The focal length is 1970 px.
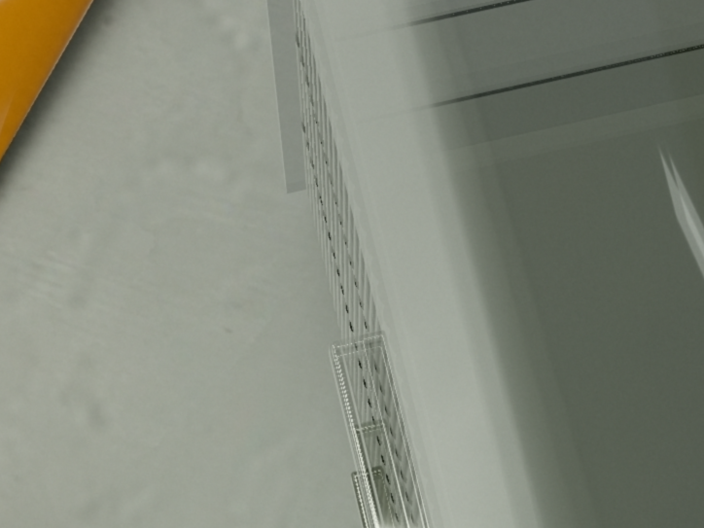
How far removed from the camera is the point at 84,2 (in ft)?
1.66

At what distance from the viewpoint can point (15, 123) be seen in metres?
0.50

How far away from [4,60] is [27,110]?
1.4 cm

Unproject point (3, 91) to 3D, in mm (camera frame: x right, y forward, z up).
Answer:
(-88, 499, 44)

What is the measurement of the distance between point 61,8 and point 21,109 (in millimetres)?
28

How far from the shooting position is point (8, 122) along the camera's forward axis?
501mm

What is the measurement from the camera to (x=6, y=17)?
0.50 m

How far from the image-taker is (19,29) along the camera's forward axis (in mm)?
499

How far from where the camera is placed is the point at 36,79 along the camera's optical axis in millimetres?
503

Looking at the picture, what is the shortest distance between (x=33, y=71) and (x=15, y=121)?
0.01m

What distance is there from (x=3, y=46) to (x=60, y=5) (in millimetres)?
18

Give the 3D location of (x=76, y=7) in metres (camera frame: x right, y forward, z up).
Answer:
(-0.071, 0.505, 0.066)

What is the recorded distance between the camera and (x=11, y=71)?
0.50 meters

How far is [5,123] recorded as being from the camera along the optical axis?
50.0cm

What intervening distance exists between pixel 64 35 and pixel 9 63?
0.054ft

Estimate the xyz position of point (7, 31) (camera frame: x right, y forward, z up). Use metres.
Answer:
(-0.087, 0.498, 0.059)

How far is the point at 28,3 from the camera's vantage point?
499 mm
